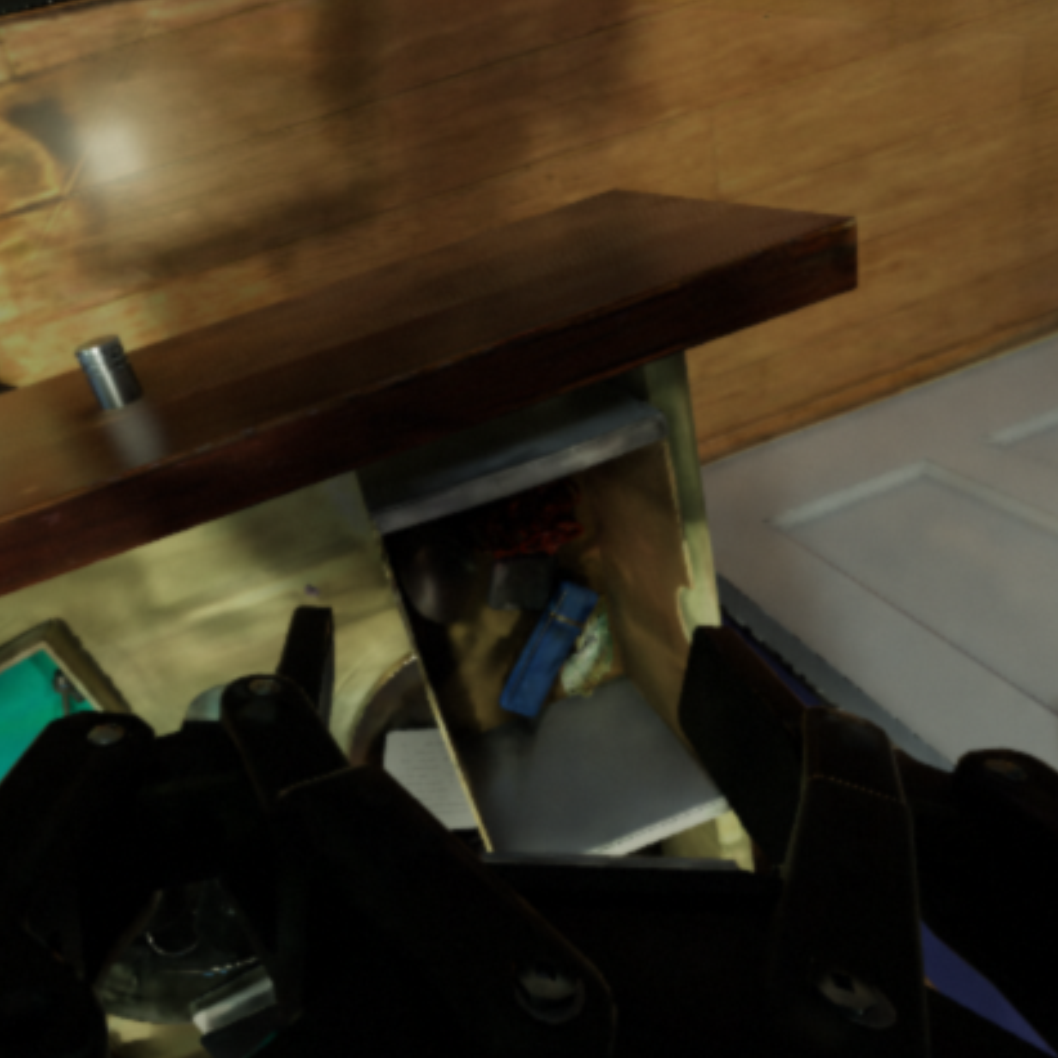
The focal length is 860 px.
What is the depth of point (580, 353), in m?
0.188
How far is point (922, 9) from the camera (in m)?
1.276
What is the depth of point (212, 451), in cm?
17.6
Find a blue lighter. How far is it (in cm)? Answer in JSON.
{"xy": [518, 696], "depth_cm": 33.3}
